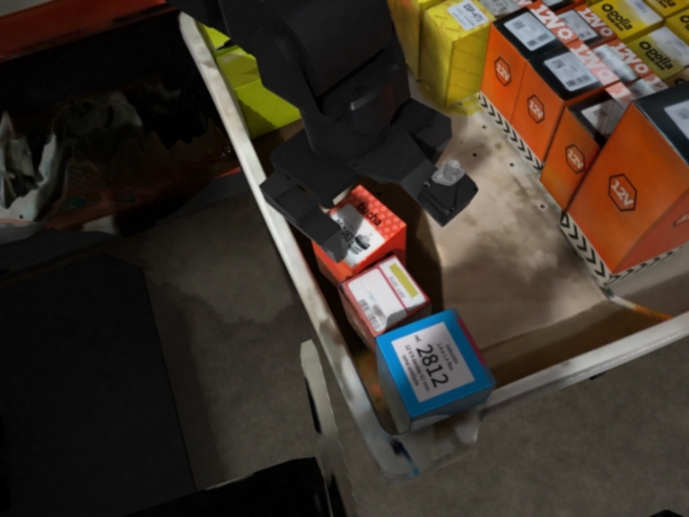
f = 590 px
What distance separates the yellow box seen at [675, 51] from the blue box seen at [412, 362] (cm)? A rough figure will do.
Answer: approx. 43 centimetres
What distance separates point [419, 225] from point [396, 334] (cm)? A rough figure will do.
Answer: approx. 21 centimetres
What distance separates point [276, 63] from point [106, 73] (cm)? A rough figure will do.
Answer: approx. 108 centimetres
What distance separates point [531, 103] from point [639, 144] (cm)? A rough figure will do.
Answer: approx. 16 centimetres
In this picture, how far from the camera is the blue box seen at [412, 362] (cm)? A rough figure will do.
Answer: approx. 40 centimetres
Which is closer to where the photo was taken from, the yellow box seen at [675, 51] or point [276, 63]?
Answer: point [276, 63]
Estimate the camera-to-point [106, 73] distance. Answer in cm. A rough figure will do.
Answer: approx. 126 centimetres
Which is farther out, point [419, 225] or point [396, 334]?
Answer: point [419, 225]
